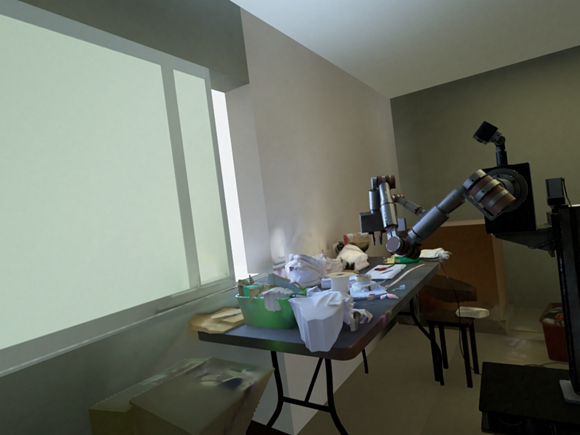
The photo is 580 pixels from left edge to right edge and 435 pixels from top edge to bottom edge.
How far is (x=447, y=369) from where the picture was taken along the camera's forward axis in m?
2.662

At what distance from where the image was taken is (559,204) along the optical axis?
4.838 ft

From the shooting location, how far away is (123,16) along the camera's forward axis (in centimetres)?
140.9

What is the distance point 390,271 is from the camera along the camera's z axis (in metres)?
2.158

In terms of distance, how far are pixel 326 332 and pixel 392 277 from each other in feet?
3.339

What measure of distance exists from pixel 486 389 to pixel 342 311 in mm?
959

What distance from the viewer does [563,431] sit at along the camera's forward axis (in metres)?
1.366

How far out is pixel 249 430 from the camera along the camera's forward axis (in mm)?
1182

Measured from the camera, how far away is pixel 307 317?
3.767 feet

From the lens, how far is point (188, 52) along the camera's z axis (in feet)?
5.514

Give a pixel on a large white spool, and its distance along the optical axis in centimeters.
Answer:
[339,284], 145.6 centimeters

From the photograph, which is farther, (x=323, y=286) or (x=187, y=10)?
(x=323, y=286)

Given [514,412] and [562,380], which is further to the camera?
[562,380]

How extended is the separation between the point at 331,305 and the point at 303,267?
833mm

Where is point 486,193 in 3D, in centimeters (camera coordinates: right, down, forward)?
(67.3, -8.0, 121.8)

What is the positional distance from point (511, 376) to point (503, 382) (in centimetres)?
7.5

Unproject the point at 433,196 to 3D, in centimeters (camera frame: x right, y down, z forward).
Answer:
(166.3, -24.0, 414.2)

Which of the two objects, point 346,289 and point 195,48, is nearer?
point 346,289
